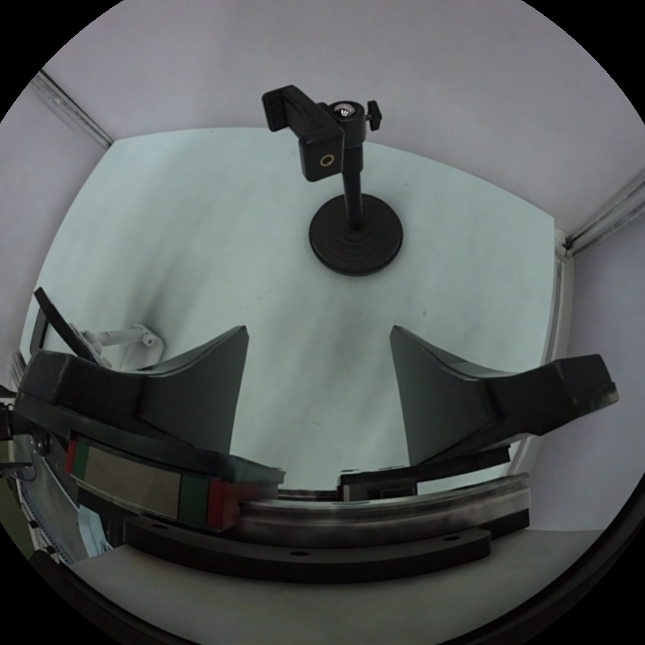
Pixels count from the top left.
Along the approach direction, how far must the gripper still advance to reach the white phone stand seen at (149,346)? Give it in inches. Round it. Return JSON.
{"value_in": 3}

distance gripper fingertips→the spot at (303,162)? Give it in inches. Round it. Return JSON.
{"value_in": 4}

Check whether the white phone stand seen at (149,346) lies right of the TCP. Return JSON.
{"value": false}

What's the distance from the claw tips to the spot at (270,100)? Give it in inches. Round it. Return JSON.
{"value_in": 6}

